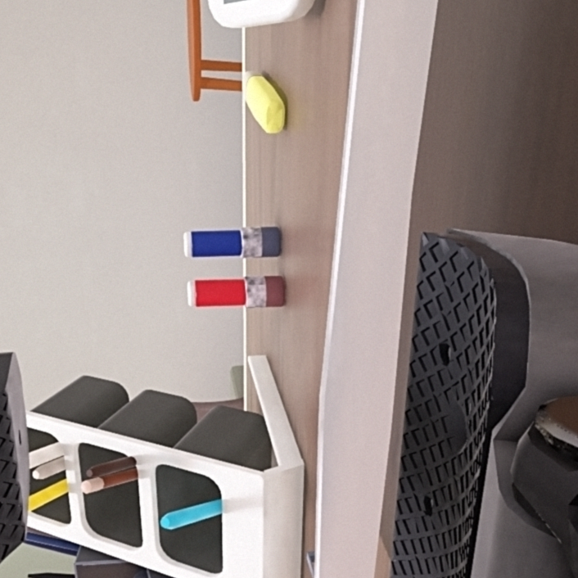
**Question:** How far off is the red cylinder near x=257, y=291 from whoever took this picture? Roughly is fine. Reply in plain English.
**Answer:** The depth is 47 centimetres.

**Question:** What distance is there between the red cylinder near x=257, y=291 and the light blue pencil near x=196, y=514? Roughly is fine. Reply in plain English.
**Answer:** 15 centimetres or so.

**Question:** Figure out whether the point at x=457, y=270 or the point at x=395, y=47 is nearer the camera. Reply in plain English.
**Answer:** The point at x=457, y=270 is nearer the lens.

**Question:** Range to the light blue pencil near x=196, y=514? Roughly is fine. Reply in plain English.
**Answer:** Somewhere near 40 centimetres.

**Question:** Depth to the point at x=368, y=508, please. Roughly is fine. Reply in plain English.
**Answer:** The point at x=368, y=508 sits about 17 centimetres away.

